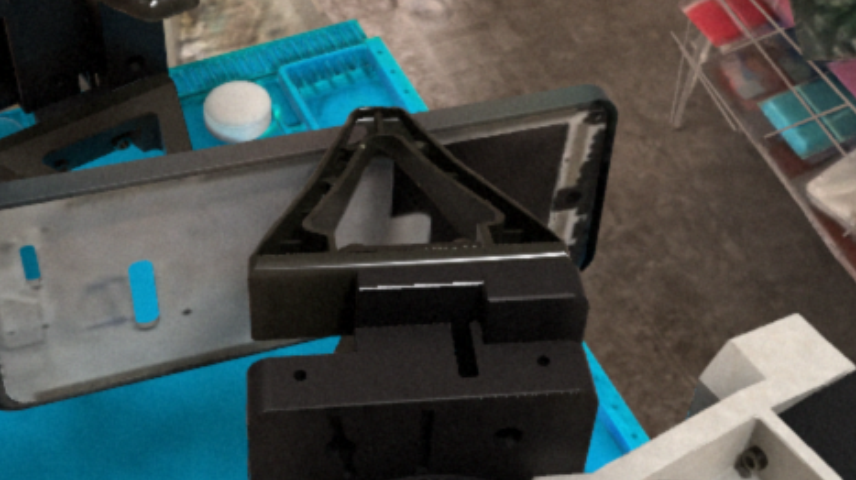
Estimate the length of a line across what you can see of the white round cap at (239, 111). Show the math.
True size ≈ 3.2 cm
Edges: (203, 111), (271, 111)
Size in the image = 271 - 203 = 68 px
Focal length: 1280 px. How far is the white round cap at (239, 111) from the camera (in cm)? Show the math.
Depth = focal length * true size / size in the image = 1280 * 3.2 / 68 = 60.2 cm
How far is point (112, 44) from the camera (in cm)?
38.9
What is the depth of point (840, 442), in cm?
27.3
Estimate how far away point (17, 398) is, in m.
0.32
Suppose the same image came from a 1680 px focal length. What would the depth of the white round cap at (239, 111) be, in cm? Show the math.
Depth = focal length * true size / size in the image = 1680 * 3.2 / 68 = 79.1 cm
